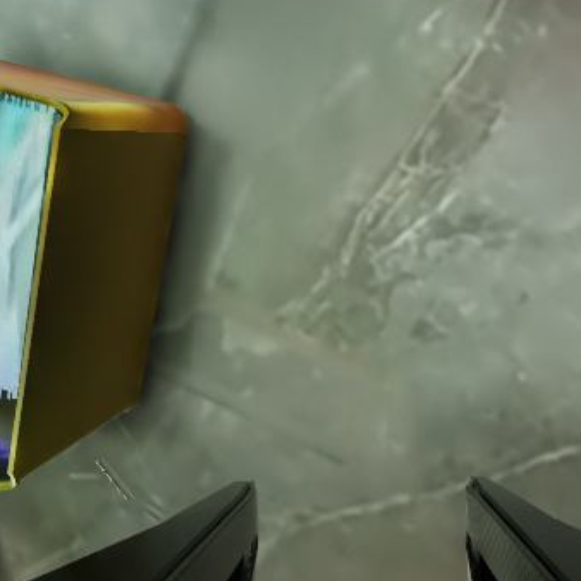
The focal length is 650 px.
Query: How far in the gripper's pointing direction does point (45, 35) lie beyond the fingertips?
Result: 106 mm
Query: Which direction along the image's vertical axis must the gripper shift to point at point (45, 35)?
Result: Up
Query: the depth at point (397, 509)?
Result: 221 mm
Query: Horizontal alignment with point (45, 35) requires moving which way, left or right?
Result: Left
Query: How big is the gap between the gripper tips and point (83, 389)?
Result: 107 mm
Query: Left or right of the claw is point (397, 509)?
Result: Right
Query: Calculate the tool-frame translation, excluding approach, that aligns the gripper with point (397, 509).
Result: 11 mm to the right; 51 mm down
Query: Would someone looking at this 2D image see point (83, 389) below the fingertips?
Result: No
